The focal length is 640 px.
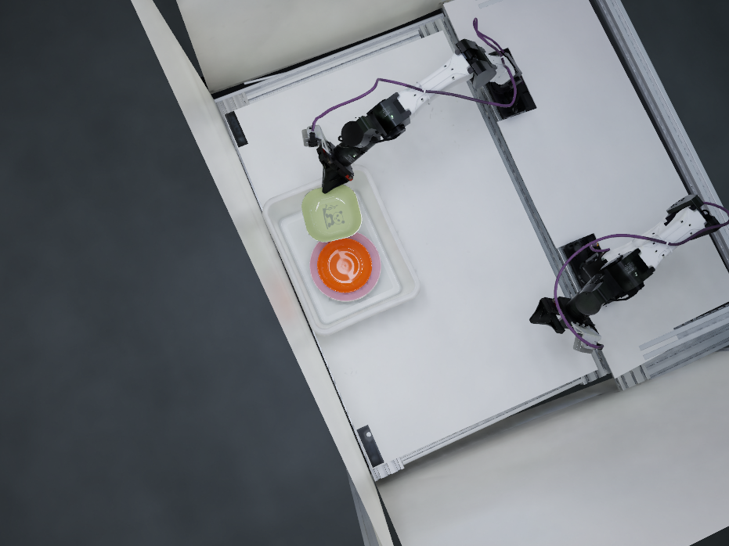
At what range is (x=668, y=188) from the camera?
191.2cm

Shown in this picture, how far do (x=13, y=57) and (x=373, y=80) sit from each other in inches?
65.61

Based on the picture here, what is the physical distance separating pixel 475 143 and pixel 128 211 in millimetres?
1443

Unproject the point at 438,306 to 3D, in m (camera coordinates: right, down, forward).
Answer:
(0.208, 0.095, 1.821)

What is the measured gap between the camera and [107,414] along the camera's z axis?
244.3 centimetres

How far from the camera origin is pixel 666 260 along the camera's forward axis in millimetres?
1878

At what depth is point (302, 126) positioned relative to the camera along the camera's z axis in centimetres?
187.6

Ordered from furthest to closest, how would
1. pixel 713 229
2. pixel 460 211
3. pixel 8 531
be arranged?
pixel 8 531, pixel 460 211, pixel 713 229

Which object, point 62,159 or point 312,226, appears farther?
point 62,159

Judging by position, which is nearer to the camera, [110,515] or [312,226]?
[312,226]

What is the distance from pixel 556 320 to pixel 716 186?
1673mm

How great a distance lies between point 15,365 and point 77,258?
0.470 meters

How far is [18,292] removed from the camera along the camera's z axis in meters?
2.492

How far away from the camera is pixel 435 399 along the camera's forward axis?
1781 mm

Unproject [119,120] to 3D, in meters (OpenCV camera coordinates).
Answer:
(-1.003, -0.626, 2.624)

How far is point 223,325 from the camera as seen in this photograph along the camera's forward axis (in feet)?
8.280

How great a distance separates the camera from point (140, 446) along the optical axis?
243.4 centimetres
